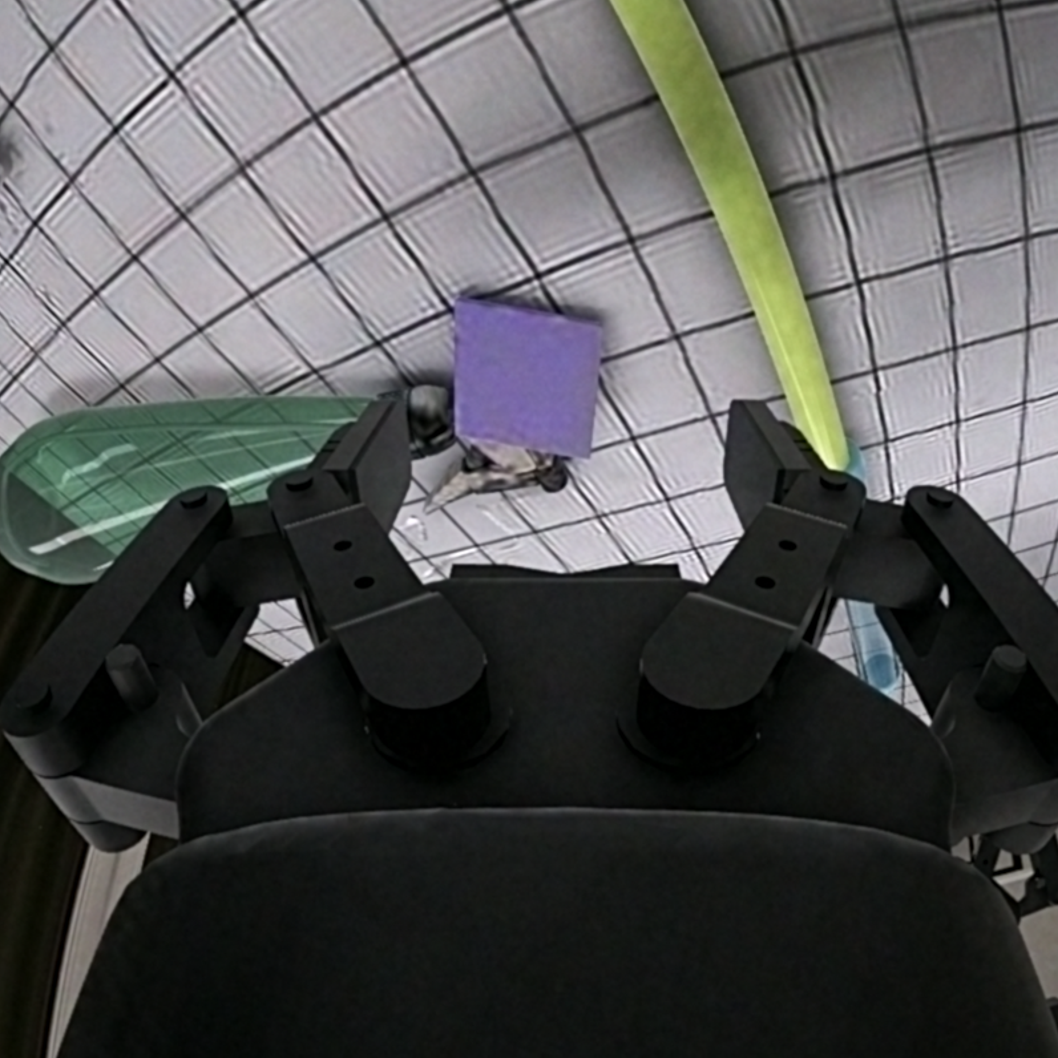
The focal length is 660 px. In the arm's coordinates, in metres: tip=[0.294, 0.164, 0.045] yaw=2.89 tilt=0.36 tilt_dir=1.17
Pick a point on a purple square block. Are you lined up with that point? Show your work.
Purple square block: at (544, 354)
Where the gripper would land: (585, 218)
Offset right in the picture ≈ -0.015 m
Offset up in the picture ≈ -0.050 m
Picture right, in the arm's axes = (cos(yaw), sin(yaw)) = (cos(2.89), sin(2.89)) = (-0.969, 0.249)
Picture up, in the arm's axes = (-sin(yaw), cos(yaw)) = (-0.249, -0.969)
Move = offset right * picture right + offset up * picture up = -0.015 * (-0.969, 0.249) + (-0.050) * (-0.249, -0.969) = (0.027, 0.045) m
Target = tip + move = (0.294, 0.164) + (0.027, 0.045) = (0.321, 0.209) m
Length of the move = sqrt(0.027^2 + 0.045^2) = 0.052 m
Lined up (within 0.02 m)? 0.052 >= 0.02, so no
